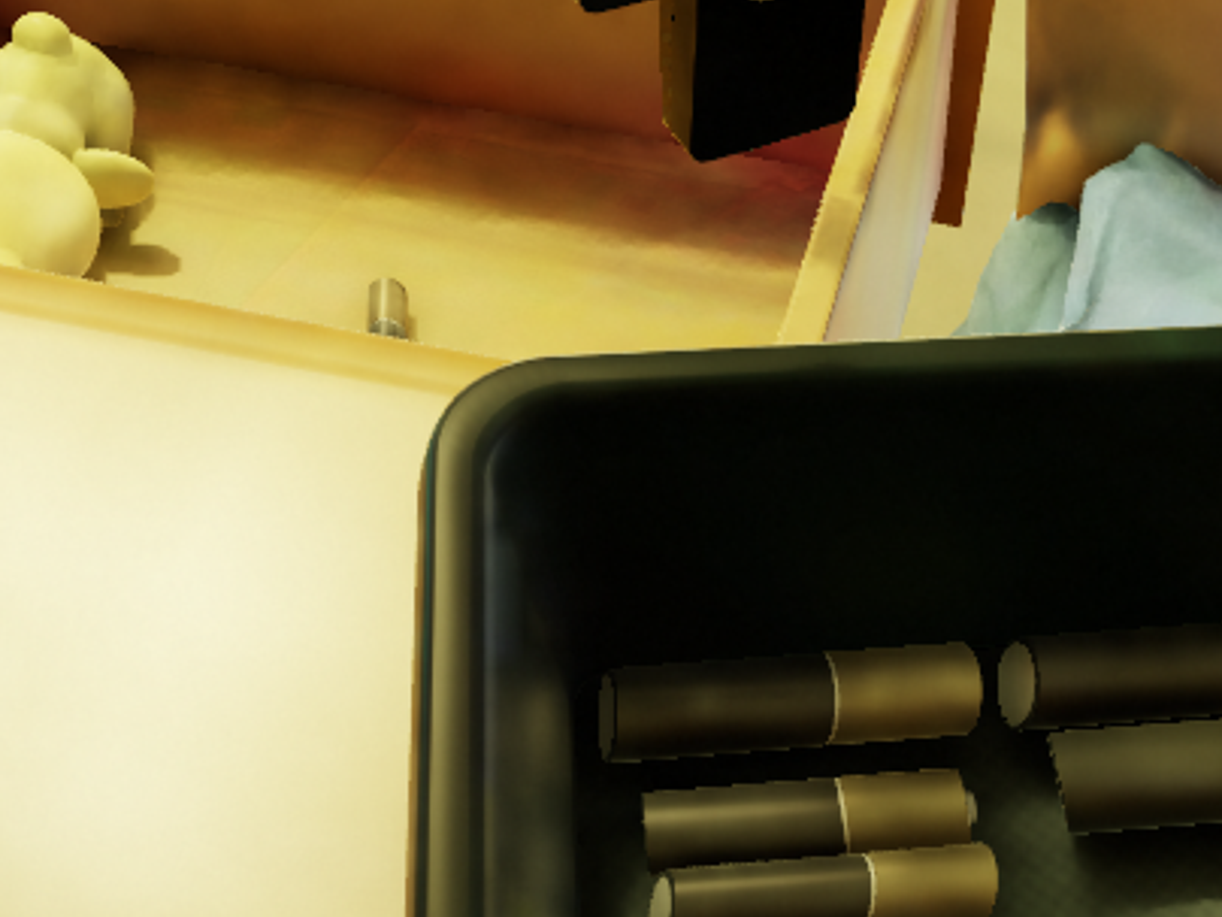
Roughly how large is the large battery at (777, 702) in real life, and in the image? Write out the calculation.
True size ≈ 5.1 cm
Opposite edges: (599, 716), (982, 687)
Size in the image = √((982 − 599)² + (716 − 687)²) = 384 px
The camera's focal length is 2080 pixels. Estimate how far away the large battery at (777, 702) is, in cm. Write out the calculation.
Depth = focal length × true size / size in the image = 2080 × 5.1 / 384 = 27.6 cm
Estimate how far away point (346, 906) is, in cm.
26.7
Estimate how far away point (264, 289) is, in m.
0.571
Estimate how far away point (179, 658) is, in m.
0.292
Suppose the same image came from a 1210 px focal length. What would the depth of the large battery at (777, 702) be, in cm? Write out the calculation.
Depth = focal length × true size / size in the image = 1210 × 5.1 / 384 = 16.1 cm
